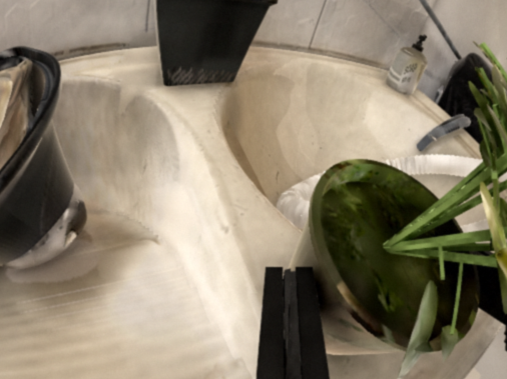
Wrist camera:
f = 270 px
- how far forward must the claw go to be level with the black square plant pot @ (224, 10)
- about 9.9 inches
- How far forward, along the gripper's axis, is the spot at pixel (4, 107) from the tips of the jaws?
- about 4.4 inches
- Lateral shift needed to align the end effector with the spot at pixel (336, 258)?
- right by 0.8 inches
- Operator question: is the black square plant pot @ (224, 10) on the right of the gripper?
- no
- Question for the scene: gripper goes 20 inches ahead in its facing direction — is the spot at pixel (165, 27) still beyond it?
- no
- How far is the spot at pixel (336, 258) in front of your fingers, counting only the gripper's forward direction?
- about 0.3 inches
